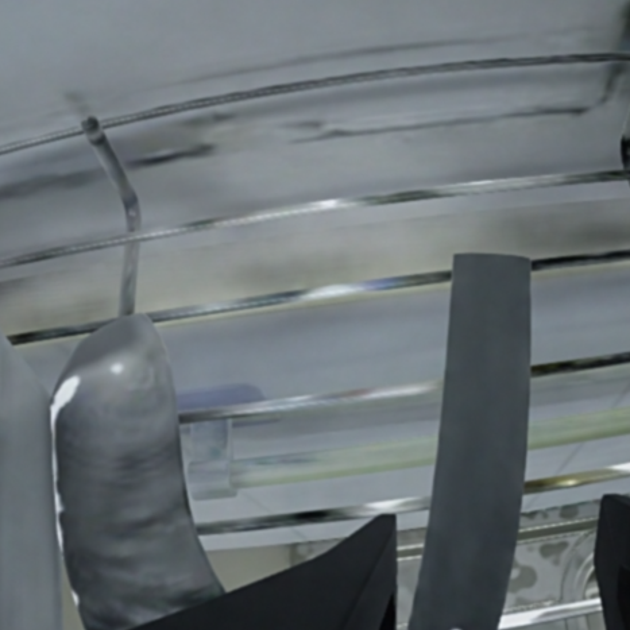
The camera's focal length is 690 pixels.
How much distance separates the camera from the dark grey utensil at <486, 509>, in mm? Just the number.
129
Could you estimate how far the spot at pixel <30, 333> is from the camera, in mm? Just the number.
169
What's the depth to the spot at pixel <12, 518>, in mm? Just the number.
115
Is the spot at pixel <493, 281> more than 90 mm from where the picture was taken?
yes
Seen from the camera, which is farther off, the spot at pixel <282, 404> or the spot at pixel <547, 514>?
spot at pixel <547, 514>
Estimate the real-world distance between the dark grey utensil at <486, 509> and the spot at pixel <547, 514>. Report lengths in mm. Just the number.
680
